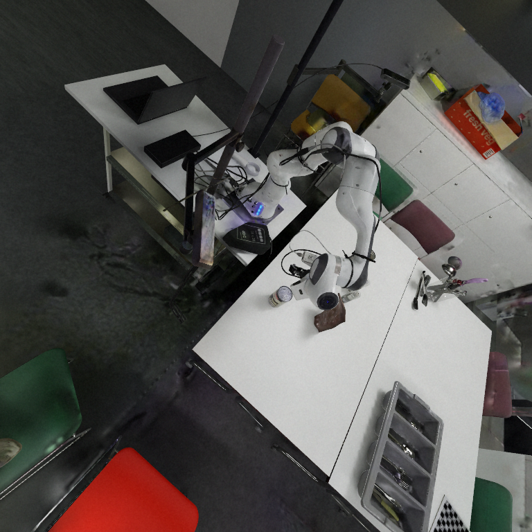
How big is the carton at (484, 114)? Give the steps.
Actual size ≈ 48.2 cm
Edge pixels: (466, 93), (510, 143)
Apparent size = √((510 - 466)² + (143 - 93)²) = 67 px
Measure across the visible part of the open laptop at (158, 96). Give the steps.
Actual size ≈ 41.2 cm
Edge pixels: (119, 106), (200, 87)
Apparent size = √((200 - 119)² + (106 - 87)²) = 83 px
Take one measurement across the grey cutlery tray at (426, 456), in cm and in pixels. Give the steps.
Actual size ≈ 33.0 cm
Edge pixels: (367, 452), (438, 463)
Apparent size = √((438 - 367)² + (463 - 452)²) = 72 px
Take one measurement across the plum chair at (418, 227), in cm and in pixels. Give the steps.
Actual size ≈ 47.5 cm
Edge pixels: (401, 209), (439, 249)
Apparent size = √((439 - 401)² + (249 - 209)²) = 55 px
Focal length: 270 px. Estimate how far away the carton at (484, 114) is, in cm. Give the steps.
Distance from the camera = focal length × actual size / apparent size = 270 × 48.2 / 67 = 194.2 cm
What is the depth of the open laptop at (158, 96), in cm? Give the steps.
Distance from the camera = focal length × actual size / apparent size = 270 × 41.2 / 83 = 134.0 cm
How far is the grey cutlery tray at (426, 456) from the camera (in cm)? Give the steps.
Distance from the camera = focal length × actual size / apparent size = 270 × 33.0 / 72 = 123.8 cm
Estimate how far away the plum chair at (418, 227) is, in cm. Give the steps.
Distance from the camera = focal length × actual size / apparent size = 270 × 47.5 / 55 = 233.2 cm
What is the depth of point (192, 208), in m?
0.686
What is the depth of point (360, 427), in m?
1.236
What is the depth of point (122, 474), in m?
1.054
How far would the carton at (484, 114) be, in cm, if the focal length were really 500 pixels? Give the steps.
Distance from the camera = focal length × actual size / apparent size = 500 × 48.2 / 67 = 359.7 cm
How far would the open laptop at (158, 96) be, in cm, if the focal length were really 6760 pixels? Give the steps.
Distance from the camera = focal length × actual size / apparent size = 6760 × 41.2 / 83 = 3355.6 cm
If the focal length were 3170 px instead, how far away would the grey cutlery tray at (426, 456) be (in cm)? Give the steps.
Distance from the camera = focal length × actual size / apparent size = 3170 × 33.0 / 72 = 1452.9 cm
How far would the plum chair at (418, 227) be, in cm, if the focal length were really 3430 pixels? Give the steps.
Distance from the camera = focal length × actual size / apparent size = 3430 × 47.5 / 55 = 2962.3 cm
